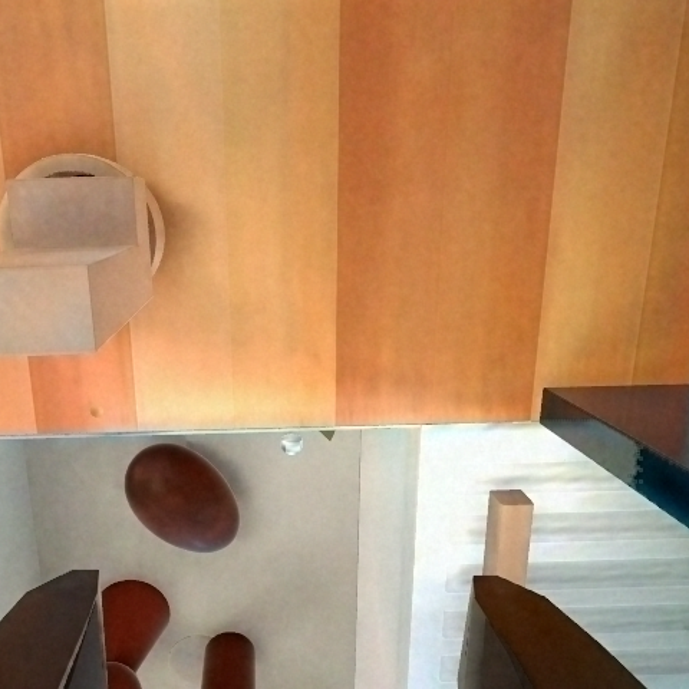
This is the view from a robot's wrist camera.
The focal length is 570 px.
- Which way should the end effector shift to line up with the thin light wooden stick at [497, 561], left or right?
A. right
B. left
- A
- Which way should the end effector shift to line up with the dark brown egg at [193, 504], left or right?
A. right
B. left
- B
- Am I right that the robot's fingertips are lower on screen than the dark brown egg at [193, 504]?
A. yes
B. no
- A
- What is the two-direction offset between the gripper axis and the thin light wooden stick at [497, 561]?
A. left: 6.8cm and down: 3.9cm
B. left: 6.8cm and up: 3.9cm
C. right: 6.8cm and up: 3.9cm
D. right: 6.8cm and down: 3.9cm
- D
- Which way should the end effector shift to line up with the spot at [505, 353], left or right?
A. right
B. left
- A
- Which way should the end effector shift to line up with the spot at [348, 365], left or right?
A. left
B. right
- B
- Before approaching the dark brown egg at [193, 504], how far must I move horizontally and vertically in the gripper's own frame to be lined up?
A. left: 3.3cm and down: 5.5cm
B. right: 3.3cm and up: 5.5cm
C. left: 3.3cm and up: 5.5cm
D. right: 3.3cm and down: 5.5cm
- A
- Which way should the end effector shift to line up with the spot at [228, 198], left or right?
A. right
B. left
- B
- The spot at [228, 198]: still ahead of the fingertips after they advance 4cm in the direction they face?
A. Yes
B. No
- A
